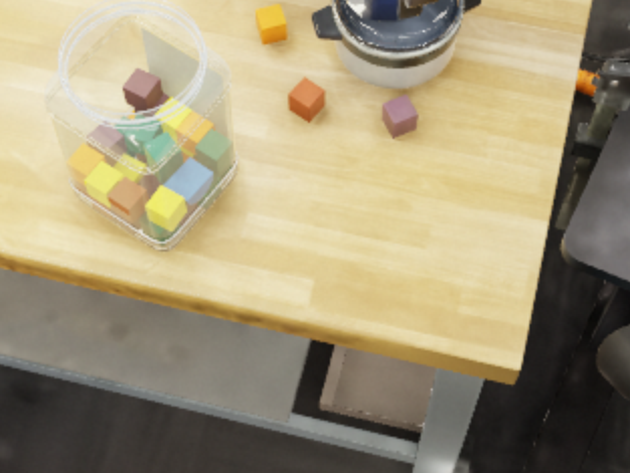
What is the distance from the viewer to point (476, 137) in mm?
1153

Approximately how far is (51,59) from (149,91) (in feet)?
0.552

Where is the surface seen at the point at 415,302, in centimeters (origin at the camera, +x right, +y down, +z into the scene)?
(9.0, 5.9, 107.2)

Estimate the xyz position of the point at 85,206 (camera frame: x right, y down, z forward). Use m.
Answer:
(-0.214, -0.028, 1.121)

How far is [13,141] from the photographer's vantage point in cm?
115.5

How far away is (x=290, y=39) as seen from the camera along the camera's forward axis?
1.209 m

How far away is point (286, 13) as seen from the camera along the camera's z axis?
122.5 cm

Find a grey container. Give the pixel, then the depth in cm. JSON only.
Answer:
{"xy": [325, 21], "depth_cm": 115.1}

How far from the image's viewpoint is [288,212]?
3.663 ft

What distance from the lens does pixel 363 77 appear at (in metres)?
1.172

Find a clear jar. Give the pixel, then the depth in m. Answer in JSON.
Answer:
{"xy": [121, 147], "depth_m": 0.961}

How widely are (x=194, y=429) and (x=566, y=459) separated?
546mm

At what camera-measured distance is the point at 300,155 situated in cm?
114.5

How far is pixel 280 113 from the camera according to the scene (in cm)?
116.8
